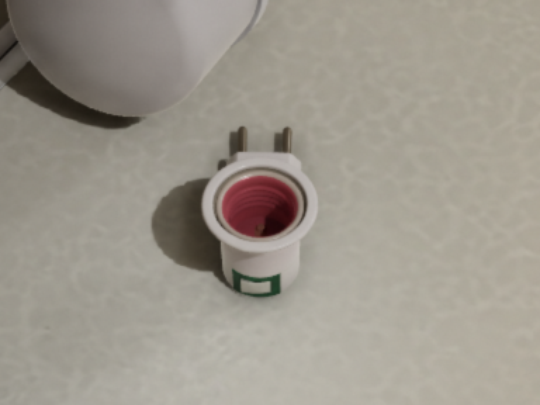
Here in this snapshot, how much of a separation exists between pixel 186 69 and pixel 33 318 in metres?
0.121

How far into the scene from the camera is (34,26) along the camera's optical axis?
3.129 feet

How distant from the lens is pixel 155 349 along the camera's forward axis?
933mm

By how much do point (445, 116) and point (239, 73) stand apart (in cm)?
9.4

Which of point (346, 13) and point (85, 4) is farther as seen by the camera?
point (346, 13)

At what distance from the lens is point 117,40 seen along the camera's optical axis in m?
0.934

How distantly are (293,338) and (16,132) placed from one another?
16.2 centimetres

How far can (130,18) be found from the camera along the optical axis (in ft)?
3.042

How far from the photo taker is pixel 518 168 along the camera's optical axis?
98.6 centimetres

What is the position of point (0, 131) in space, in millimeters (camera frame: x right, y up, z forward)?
(-118, 31, 999)

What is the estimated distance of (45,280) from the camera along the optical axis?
953 millimetres

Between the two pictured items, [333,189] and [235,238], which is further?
[333,189]

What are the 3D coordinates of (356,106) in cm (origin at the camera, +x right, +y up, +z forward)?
(3.8, 4.3, 100.6)

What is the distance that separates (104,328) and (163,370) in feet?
0.106

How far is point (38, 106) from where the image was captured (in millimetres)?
1007

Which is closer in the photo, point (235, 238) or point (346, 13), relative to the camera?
point (235, 238)

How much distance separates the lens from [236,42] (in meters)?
0.999
